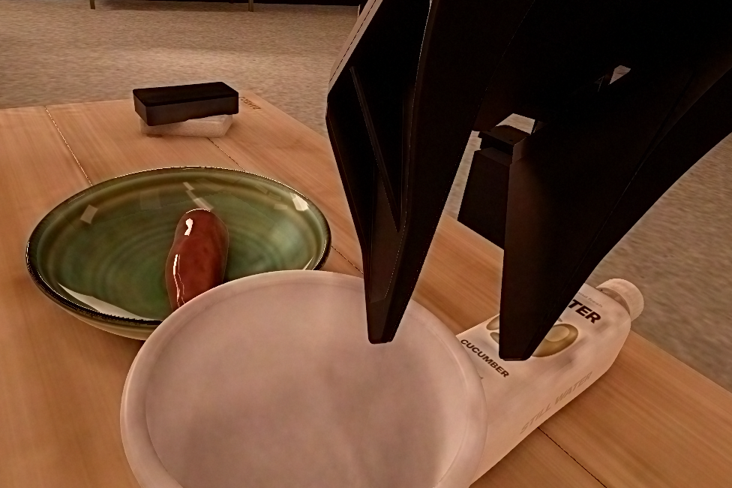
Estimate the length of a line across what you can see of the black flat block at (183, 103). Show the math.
Physical size ≈ 12.4 cm
Endpoints: (135, 108), (238, 99)
Size in pixels = sqrt((238 - 135)^2 + (108 - 99)^2) = 103 px
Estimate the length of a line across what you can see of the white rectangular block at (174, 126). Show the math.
Physical size ≈ 10.9 cm
Endpoints: (139, 126), (230, 126)
Size in pixels = 230 - 139 = 91 px
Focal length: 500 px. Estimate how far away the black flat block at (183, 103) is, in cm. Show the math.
Distance = focal length * physical size / size in pixels = 500 * 12.4 / 103 = 60.2 cm
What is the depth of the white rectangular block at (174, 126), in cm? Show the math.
Distance = focal length * physical size / size in pixels = 500 * 10.9 / 91 = 59.9 cm
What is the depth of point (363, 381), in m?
0.20
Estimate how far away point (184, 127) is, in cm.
62.1
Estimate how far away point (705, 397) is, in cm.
34.2
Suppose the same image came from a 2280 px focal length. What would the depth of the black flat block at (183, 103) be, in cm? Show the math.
Distance = focal length * physical size / size in pixels = 2280 * 12.4 / 103 = 274.5 cm
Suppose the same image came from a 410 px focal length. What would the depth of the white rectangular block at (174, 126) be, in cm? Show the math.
Distance = focal length * physical size / size in pixels = 410 * 10.9 / 91 = 49.1 cm
